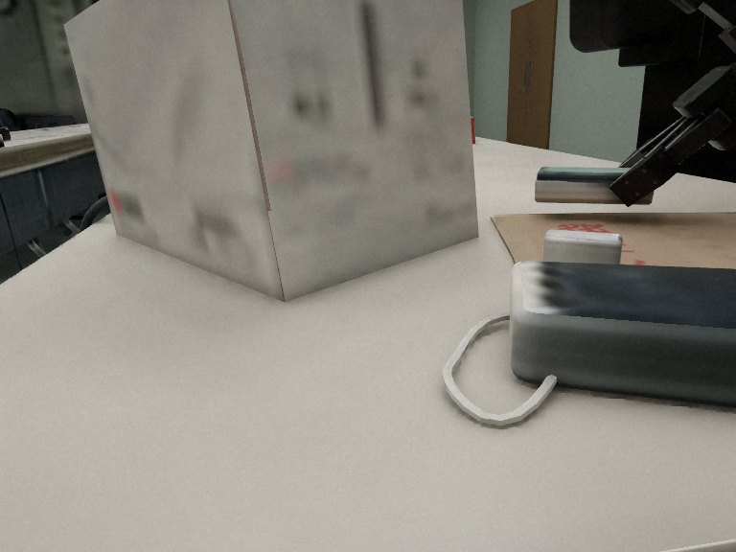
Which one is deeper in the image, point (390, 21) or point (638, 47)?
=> point (638, 47)
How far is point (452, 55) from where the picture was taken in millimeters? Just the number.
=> 445
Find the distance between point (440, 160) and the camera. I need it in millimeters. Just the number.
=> 458
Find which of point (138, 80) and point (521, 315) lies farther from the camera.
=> point (138, 80)
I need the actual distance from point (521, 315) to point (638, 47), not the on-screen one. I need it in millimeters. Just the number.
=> 1114
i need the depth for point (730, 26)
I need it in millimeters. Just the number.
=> 457
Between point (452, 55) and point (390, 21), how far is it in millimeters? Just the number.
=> 79
